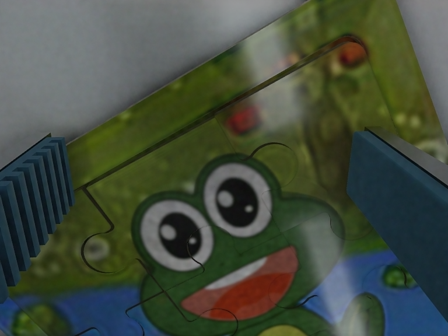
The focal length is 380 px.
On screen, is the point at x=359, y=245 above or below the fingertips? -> In the photo, the point at x=359, y=245 is below the fingertips.
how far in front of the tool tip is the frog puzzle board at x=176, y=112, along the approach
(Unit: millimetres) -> The frog puzzle board at x=176, y=112: 17 mm.
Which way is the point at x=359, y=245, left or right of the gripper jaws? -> From what I can see, right.
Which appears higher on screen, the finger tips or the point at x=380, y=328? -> In the photo, the finger tips appear higher than the point at x=380, y=328.
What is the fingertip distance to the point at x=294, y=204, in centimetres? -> 4 cm in a straight line.
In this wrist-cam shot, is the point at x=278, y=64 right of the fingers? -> Yes.
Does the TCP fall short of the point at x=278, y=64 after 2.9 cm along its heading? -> No.
